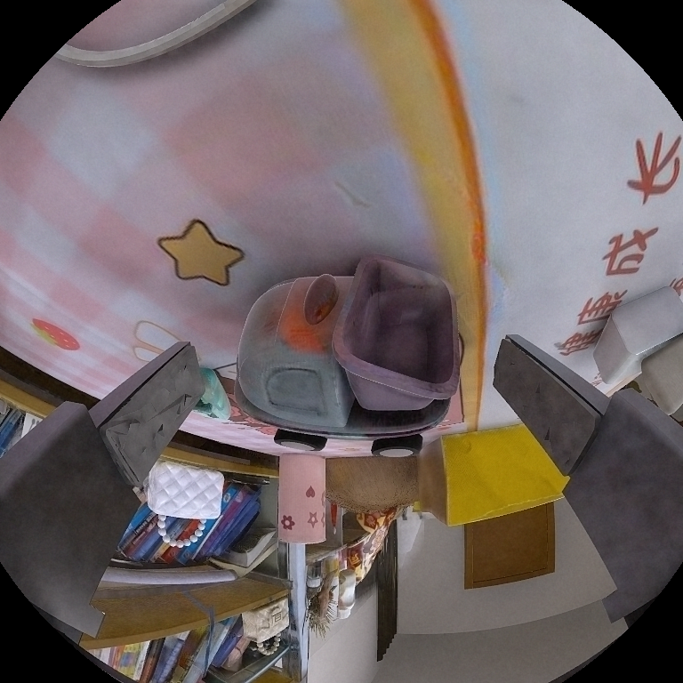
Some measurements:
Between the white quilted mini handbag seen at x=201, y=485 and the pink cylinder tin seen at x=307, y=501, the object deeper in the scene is the pink cylinder tin.
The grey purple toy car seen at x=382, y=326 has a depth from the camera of 8 cm.
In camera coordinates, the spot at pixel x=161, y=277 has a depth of 8 cm.
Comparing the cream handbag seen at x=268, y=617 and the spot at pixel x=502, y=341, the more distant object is the cream handbag seen at x=268, y=617.
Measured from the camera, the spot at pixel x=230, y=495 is 47 cm away.
